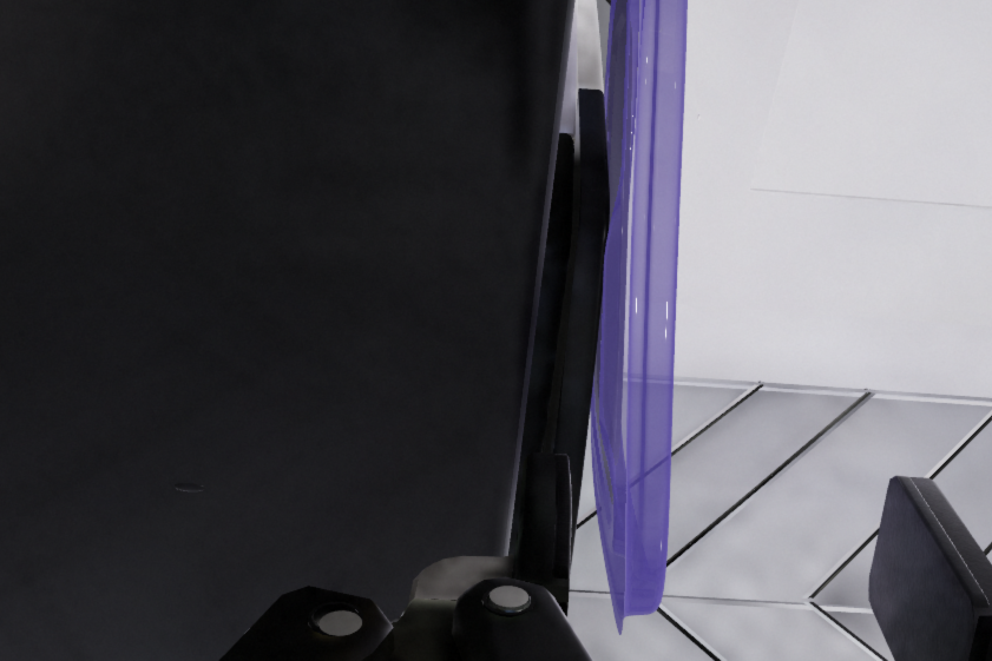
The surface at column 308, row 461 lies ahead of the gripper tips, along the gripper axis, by 5.9 cm.
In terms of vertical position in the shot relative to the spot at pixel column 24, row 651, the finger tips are further up.
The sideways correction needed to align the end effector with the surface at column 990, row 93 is 17.2 cm right.
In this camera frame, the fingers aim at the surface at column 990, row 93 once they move up.
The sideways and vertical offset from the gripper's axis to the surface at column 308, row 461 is 7.7 cm left and 2.2 cm down.
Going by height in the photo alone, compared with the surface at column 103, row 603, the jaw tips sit higher.
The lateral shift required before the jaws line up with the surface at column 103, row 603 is 13.5 cm left.
